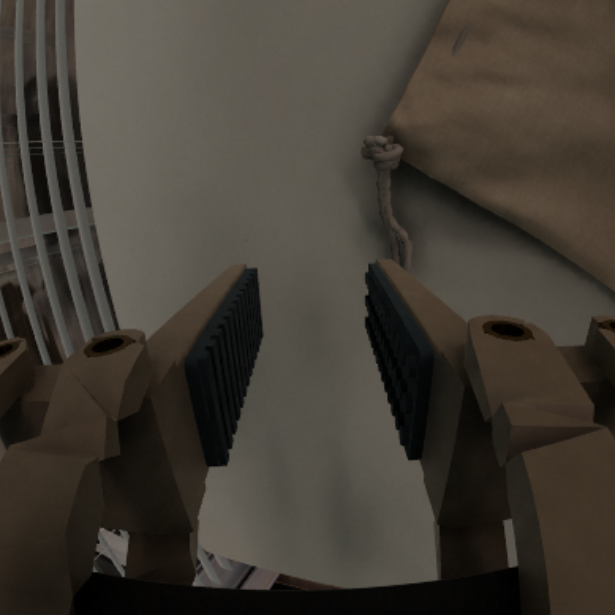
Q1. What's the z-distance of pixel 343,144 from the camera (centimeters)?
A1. 18.7 cm

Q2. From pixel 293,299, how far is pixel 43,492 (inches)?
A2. 8.0 in

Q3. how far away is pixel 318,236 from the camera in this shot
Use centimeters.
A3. 20.5 cm

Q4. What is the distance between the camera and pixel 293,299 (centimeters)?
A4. 22.1 cm

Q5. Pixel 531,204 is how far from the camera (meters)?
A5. 0.147 m

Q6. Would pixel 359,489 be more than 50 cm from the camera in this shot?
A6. nope

